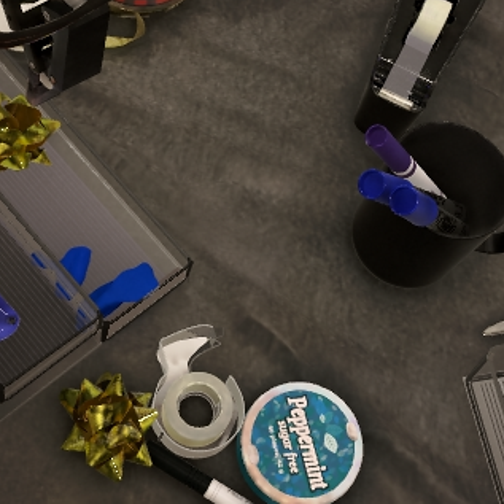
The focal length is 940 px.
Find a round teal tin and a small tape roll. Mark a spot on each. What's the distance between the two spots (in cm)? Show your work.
Round teal tin: at (277, 452), depth ≈ 58.4 cm
Small tape roll: at (224, 398), depth ≈ 59.1 cm
Gap in the image plane ≈ 4.6 cm
Depth gap = 59.1 - 58.4 = 0.7 cm
Straight-line distance = √(gap in the image plane² + depth gap²) = √(4.6² + 0.7²) = 4.7 cm
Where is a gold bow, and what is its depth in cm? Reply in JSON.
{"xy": [2, 139], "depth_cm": 63.2}
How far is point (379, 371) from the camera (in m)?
0.64
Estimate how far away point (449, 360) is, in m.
0.65
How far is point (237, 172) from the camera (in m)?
0.69
